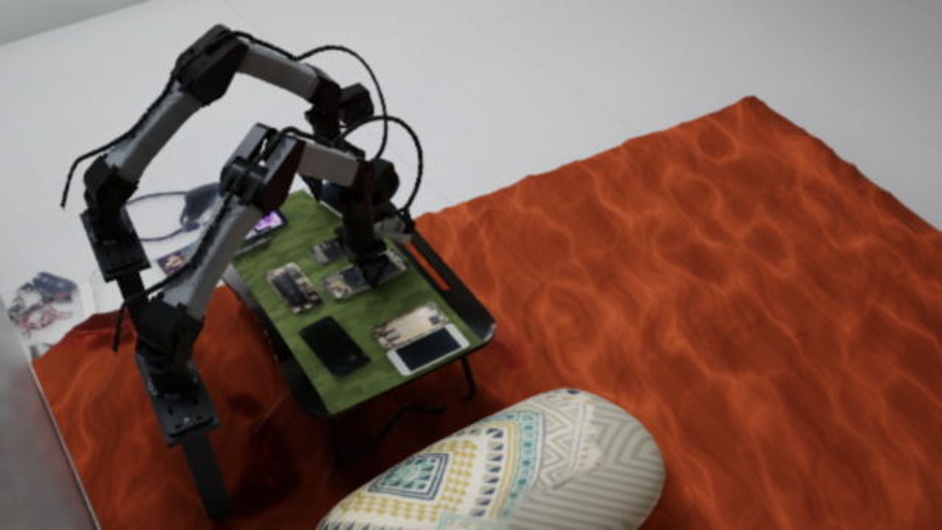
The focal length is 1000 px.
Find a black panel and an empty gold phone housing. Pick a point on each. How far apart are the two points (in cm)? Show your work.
Black panel: at (333, 357), depth ~ 180.7 cm
Empty gold phone housing: at (423, 323), depth ~ 186.4 cm
Difference in the image plane ~ 17.0 cm
Depth difference = 186.4 - 180.7 = 5.7 cm
Distance = sqrt(difference in the image plane**2 + depth difference**2) = sqrt(17.0**2 + 5.7**2) = 17.9 cm
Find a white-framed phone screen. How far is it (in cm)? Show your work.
Pixel: (402, 355)
Edge pixels: (394, 365), (460, 334)
Size in the image = sqrt((460 - 394)**2 + (365 - 334)**2) = 73 px
True size ~ 13.8 cm
Depth = focal length * true size / size in the image = 1000 * 13.8 / 73 = 189.0 cm
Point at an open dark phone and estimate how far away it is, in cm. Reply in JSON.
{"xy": [339, 290], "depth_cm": 192.9}
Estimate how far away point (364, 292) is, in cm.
193.5
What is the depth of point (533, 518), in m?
1.610
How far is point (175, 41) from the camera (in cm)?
330.4
